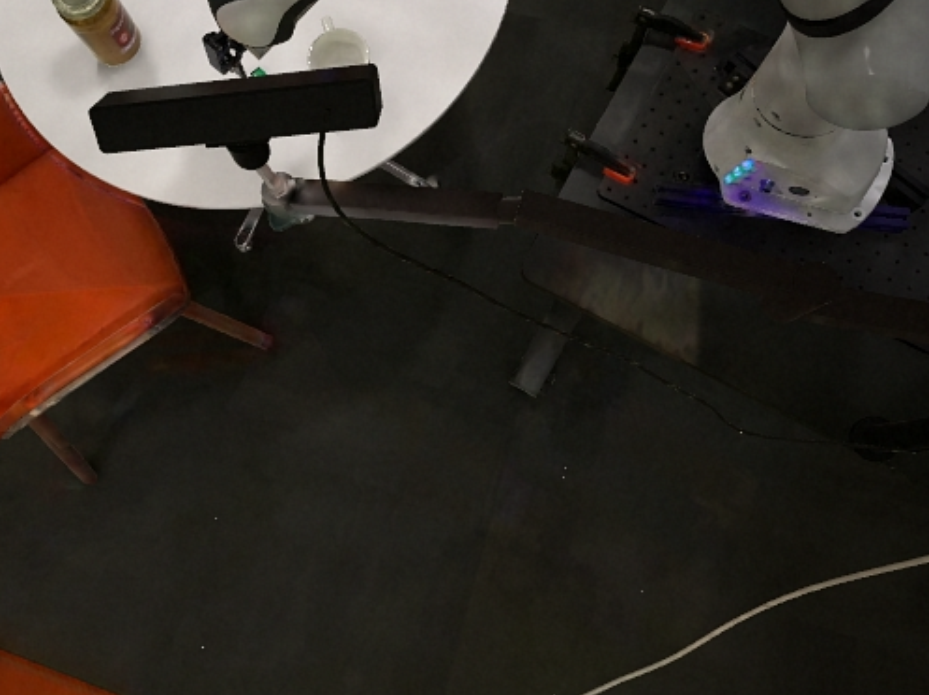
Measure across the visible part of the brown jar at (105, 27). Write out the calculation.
Actual size ≈ 8.5 cm
Edge pixels: (84, 45), (126, 11)
Size in pixels = √((126 - 84)² + (45 - 11)²) = 54 px
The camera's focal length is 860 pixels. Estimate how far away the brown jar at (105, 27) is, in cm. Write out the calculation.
Depth = focal length · actual size / size in pixels = 860 · 8.5 / 54 = 135.4 cm
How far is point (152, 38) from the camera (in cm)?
143.0
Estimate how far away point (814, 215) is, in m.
1.060
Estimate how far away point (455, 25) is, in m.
1.372
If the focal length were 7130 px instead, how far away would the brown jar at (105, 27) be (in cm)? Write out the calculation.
Depth = focal length · actual size / size in pixels = 7130 · 8.5 / 54 = 1122.3 cm
